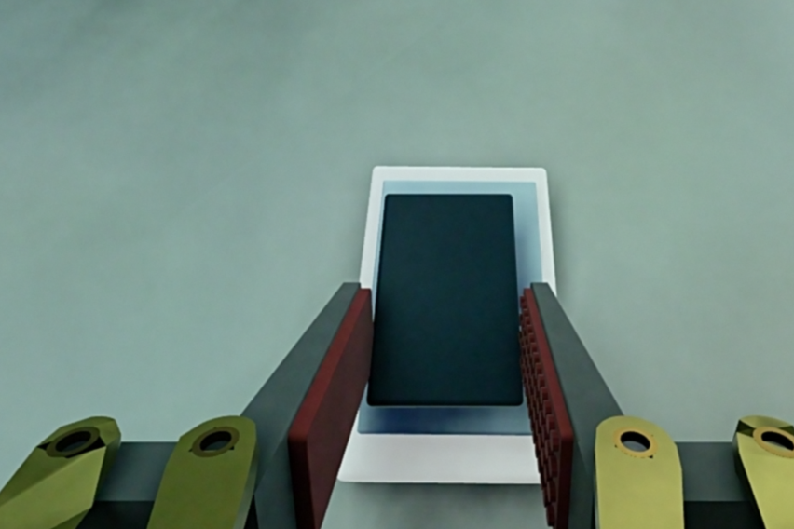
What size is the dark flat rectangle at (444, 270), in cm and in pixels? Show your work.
Physical size ~ 6.1 cm
Opposite edges: (444, 193), (444, 406)
Apparent size = 406 - 193 = 213 px
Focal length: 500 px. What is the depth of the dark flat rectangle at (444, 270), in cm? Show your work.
Depth = focal length * physical size / apparent size = 500 * 6.1 / 213 = 14.3 cm
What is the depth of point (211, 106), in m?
0.236
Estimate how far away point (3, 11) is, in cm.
26.7
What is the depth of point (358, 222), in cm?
20.7
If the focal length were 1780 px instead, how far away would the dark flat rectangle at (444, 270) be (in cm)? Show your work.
Depth = focal length * physical size / apparent size = 1780 * 6.1 / 213 = 51.0 cm
